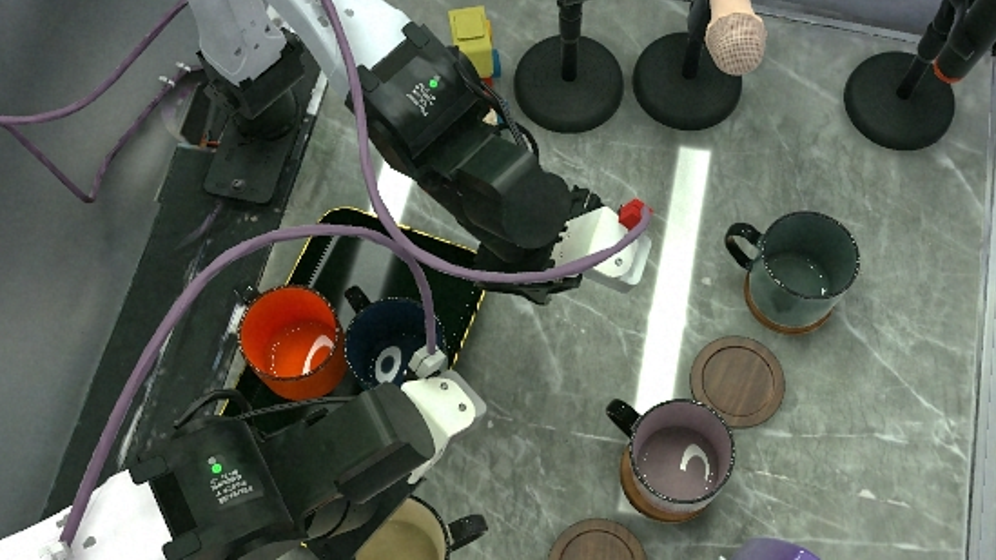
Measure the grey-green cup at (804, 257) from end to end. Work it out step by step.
Real span ≈ 10.8 cm
Edge pixels: (749, 285), (850, 234)
Span in pixels = sqrt((850 - 749)^2 + (285 - 234)^2) = 113 px
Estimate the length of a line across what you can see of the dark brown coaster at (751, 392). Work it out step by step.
Real span ≈ 9.1 cm
Edge pixels: (701, 350), (776, 409)
Span in pixels = sqrt((776 - 701)^2 + (409 - 350)^2) = 95 px
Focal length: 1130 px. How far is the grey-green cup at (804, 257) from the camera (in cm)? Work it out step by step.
Distance from the camera = focal length * real span / span in pixels = 1130 * 10.8 / 113 = 108.0 cm
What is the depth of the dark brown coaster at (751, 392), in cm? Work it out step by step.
Distance from the camera = focal length * real span / span in pixels = 1130 * 9.1 / 95 = 108.2 cm
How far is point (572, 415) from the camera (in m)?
1.076
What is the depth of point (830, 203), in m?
1.174
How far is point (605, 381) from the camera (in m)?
1.090
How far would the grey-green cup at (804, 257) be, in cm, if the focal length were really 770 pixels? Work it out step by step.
Distance from the camera = focal length * real span / span in pixels = 770 * 10.8 / 113 = 73.6 cm
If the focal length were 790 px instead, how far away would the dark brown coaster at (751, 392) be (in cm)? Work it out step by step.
Distance from the camera = focal length * real span / span in pixels = 790 * 9.1 / 95 = 75.7 cm
